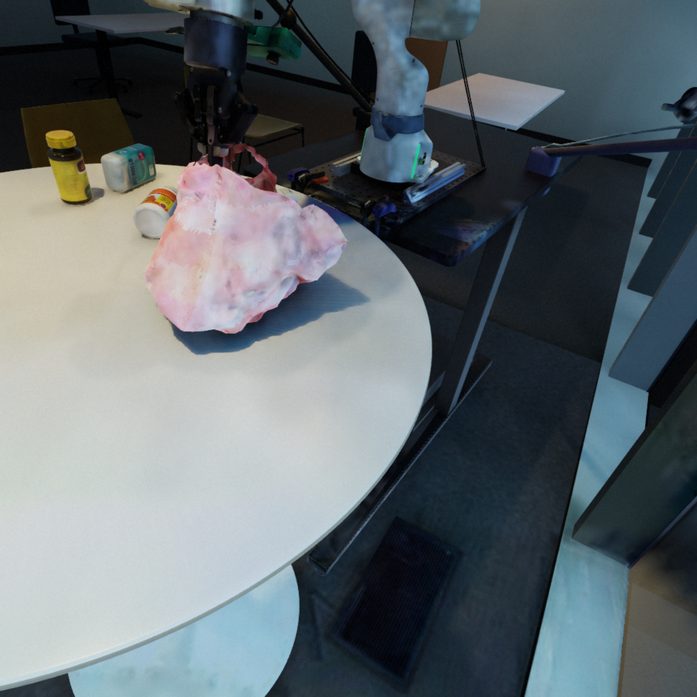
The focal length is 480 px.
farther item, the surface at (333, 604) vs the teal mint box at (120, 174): surface at (333, 604)
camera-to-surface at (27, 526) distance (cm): 40.0
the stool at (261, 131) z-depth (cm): 237.3
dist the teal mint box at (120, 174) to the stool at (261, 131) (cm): 170.9
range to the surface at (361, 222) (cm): 105.2
